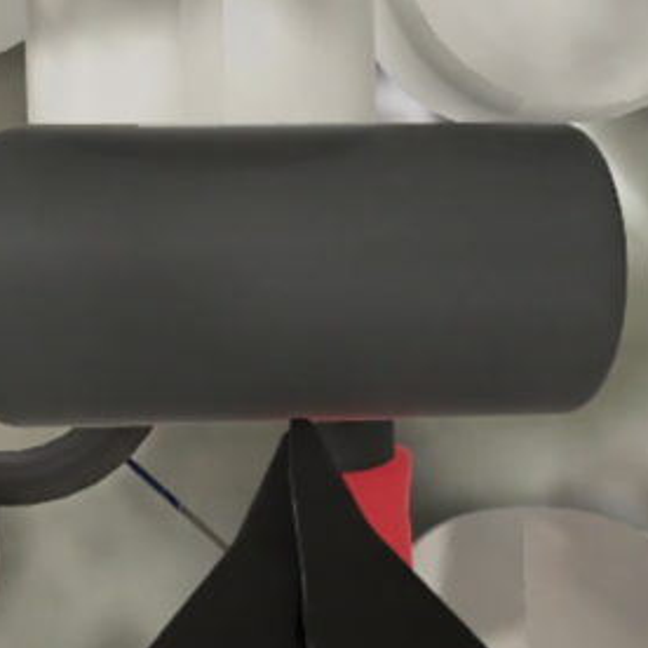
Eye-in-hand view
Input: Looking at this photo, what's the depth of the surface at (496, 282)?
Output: about 11 centimeters
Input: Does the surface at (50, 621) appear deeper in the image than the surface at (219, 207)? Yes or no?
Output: yes
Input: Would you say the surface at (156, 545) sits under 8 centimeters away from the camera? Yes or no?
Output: no
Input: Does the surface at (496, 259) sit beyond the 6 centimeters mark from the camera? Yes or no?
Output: yes
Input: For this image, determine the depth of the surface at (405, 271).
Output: about 11 centimeters
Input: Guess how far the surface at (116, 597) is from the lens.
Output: about 18 centimeters
